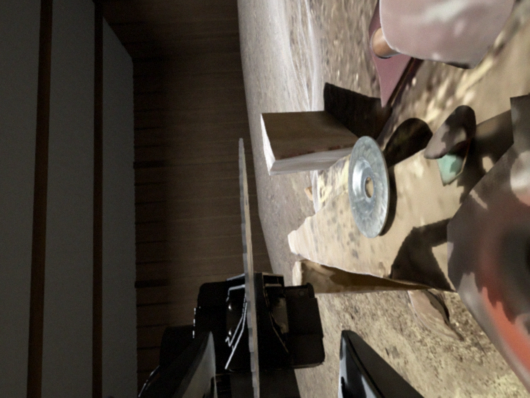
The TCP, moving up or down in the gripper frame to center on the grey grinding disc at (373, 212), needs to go 2.4 centimeters down.
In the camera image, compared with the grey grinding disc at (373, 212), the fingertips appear lower.
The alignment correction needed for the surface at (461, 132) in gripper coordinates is 9.2 centimeters right and 5.5 centimeters up.
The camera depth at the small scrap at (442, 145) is 16.5 centimeters.
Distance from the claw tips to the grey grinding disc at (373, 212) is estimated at 19.6 centimeters.
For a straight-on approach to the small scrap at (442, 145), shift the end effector 9.2 centimeters right and 4.7 centimeters up.
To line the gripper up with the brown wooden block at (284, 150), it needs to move 1.7 centimeters right.
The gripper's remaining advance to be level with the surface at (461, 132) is 8.0 centimeters.
